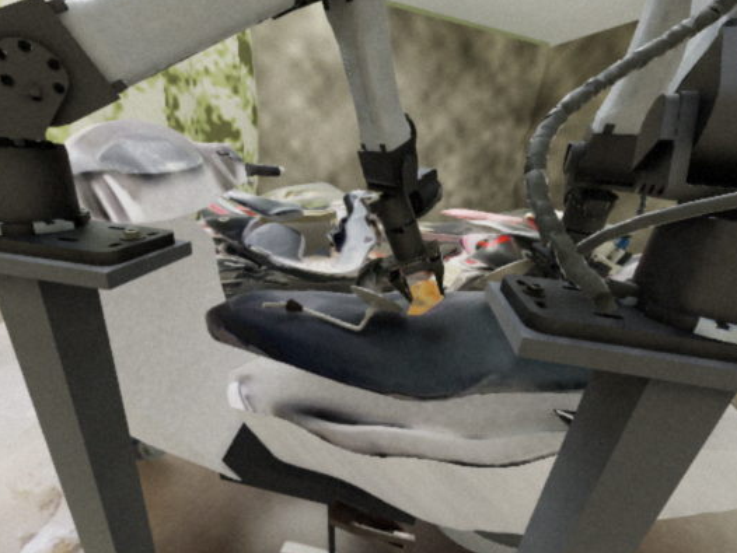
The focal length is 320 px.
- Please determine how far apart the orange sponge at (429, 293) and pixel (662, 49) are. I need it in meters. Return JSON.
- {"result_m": 0.435}
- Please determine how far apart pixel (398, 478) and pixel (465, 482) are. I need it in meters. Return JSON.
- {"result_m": 0.117}
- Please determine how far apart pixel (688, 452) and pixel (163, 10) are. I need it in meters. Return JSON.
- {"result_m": 0.474}
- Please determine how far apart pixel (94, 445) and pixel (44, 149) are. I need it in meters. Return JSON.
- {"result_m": 0.268}
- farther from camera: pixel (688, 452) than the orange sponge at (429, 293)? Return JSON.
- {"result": false}
